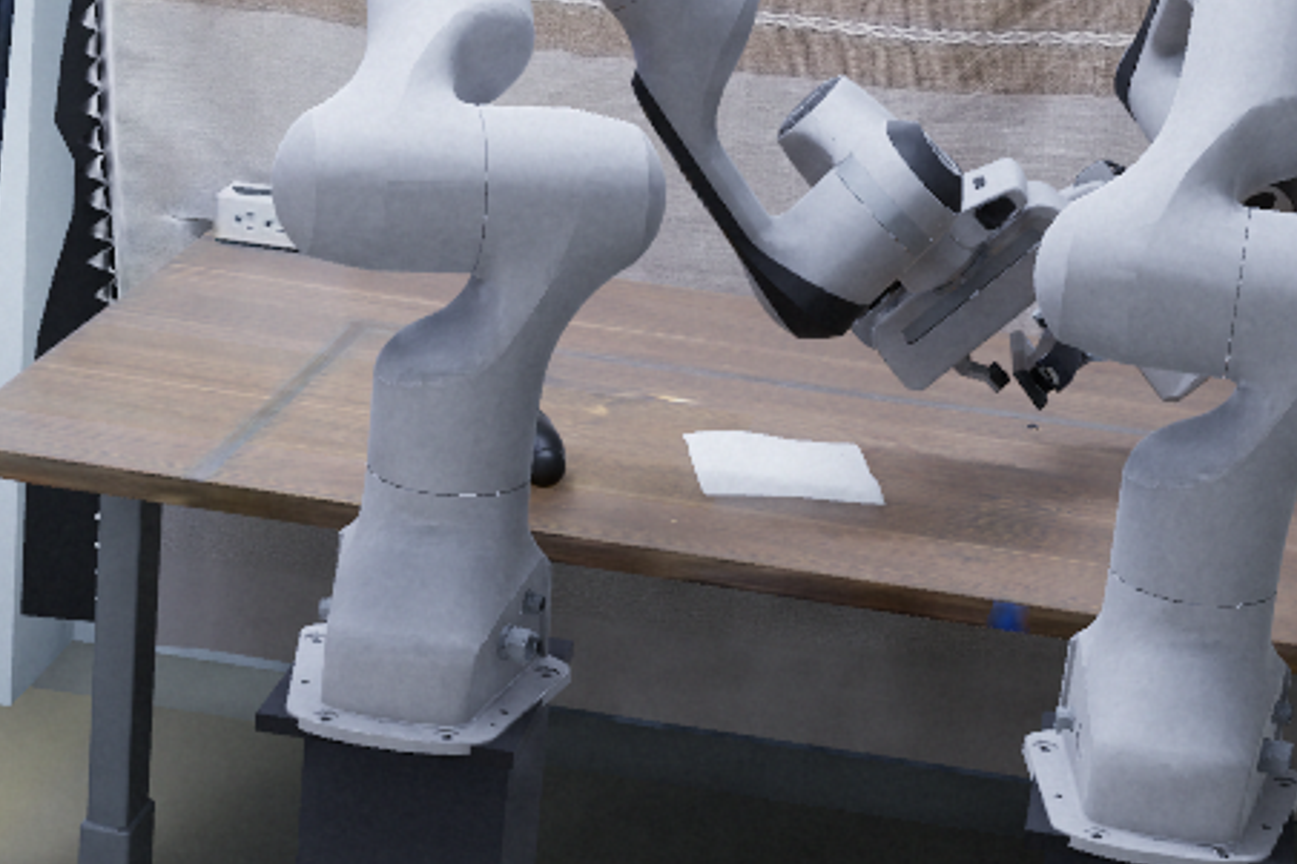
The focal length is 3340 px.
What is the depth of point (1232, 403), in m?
2.138
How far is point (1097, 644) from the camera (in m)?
2.178
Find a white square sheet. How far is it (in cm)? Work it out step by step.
Position in the image: (741, 469)
Opposite edges: (692, 460), (868, 471)
Size in pixels = √((868 - 692)² + (471 - 460)²) = 176 px
Physical size ≈ 14.7 cm
Depth = focal length × physical size / size in pixels = 3340 × 14.7 / 176 = 279.0 cm
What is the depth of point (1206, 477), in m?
2.108
